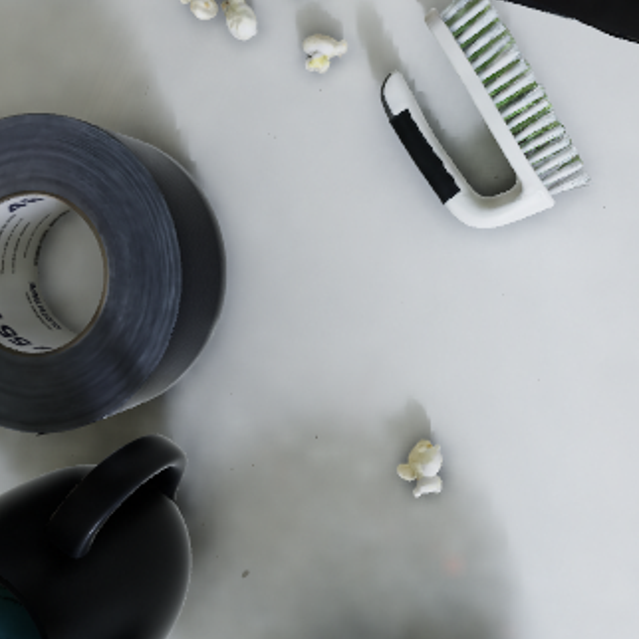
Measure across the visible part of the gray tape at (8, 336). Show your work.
Actual size ≈ 15.2 cm
Opposite edges: (8, 428), (108, 129)
Size in pixels = √((108 − 8)² + (428 − 129)²) = 315 px
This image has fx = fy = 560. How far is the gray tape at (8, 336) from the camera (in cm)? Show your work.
Depth = focal length × actual size ÷ size in pixels = 560 × 15.2 ÷ 315 = 27.0 cm
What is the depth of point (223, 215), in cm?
30.3
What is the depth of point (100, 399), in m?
0.262
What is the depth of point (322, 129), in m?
0.294
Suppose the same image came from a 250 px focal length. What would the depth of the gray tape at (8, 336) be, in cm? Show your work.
Depth = focal length × actual size ÷ size in pixels = 250 × 15.2 ÷ 315 = 12.1 cm
